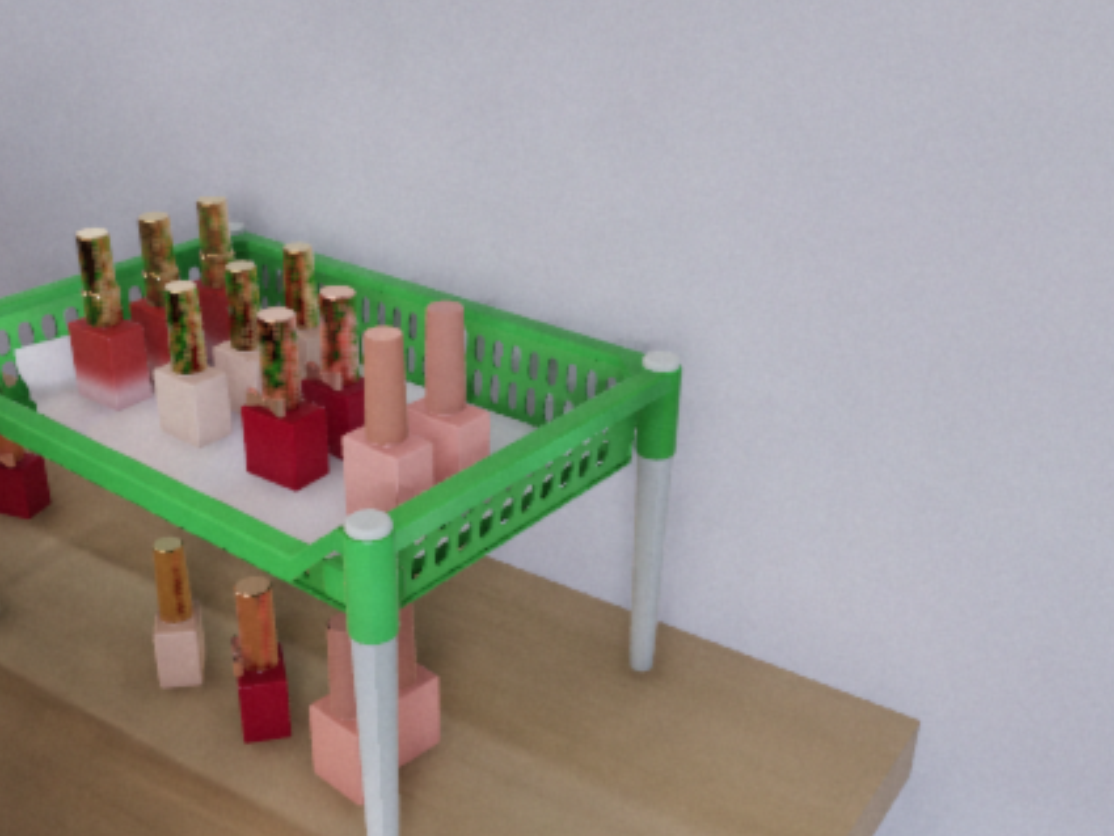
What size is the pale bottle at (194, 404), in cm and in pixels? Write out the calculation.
Physical size ~ 3.5 cm
Endpoints: (157, 408), (230, 402)
Size in the image = sqrt((230 - 157)**2 + (408 - 402)**2) = 73 px
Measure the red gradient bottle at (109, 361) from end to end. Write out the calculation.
Physical size ~ 4.1 cm
Endpoints: (105, 327), (117, 411)
Size in the image = sqrt((117 - 105)**2 + (411 - 327)**2) = 85 px
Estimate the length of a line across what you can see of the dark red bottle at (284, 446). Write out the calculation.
Physical size ~ 3.7 cm
Endpoints: (244, 450), (327, 443)
Size in the image = sqrt((327 - 244)**2 + (450 - 443)**2) = 83 px
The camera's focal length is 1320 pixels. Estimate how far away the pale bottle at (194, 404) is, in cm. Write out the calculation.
Depth = focal length * physical size / size in the image = 1320 * 3.5 / 73 = 63.3 cm
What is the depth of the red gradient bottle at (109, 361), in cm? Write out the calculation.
Depth = focal length * physical size / size in the image = 1320 * 4.1 / 85 = 63.7 cm
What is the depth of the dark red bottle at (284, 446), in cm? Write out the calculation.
Depth = focal length * physical size / size in the image = 1320 * 3.7 / 83 = 58.8 cm
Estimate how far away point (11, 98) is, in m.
0.844
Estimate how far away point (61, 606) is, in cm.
70.3
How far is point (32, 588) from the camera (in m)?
0.718
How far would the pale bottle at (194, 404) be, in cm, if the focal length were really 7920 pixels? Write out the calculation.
Depth = focal length * physical size / size in the image = 7920 * 3.5 / 73 = 379.7 cm
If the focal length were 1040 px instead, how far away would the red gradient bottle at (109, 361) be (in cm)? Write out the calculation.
Depth = focal length * physical size / size in the image = 1040 * 4.1 / 85 = 50.2 cm
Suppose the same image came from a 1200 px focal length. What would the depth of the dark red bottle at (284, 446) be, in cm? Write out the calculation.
Depth = focal length * physical size / size in the image = 1200 * 3.7 / 83 = 53.5 cm
